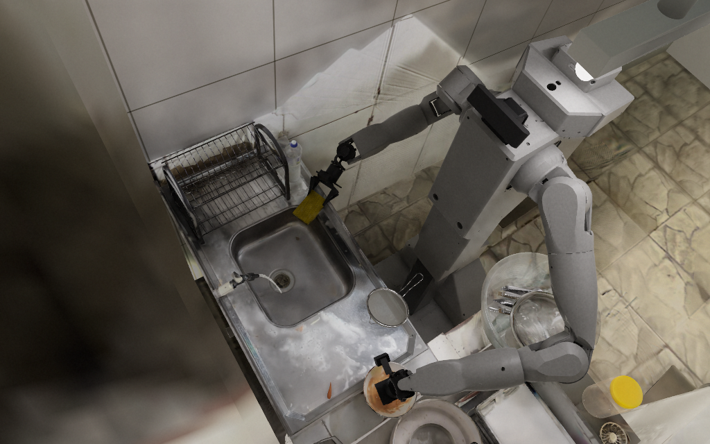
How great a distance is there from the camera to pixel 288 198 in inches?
76.94

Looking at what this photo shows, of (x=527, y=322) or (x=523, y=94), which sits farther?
(x=527, y=322)

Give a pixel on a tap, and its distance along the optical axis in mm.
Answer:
(221, 293), 1554 mm

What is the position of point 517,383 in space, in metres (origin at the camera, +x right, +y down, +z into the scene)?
(0.428, 0.424, 1.345)

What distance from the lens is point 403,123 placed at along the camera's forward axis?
1.879 m

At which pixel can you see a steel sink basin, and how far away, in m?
(326, 244), 1.971 m

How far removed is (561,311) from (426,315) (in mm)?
1145

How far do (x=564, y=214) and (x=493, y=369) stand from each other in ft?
1.449

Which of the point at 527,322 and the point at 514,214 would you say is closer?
the point at 527,322

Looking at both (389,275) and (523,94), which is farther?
(389,275)

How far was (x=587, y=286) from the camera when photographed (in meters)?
1.301

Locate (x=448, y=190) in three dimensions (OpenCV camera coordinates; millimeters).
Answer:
(283, -95, 1543)

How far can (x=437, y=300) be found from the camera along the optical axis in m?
2.493

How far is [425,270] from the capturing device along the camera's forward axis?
6.929ft

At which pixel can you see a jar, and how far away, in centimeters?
(598, 397), 182.2 centimeters

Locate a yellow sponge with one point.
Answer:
(308, 207)

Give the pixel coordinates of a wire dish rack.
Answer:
(175, 185)

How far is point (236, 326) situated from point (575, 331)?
1.035 metres

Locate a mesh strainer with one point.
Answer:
[384, 315]

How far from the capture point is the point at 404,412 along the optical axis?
1.568 meters

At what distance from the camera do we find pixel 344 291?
1927mm

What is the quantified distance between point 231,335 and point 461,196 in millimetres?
1115

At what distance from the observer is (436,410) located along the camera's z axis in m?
2.070
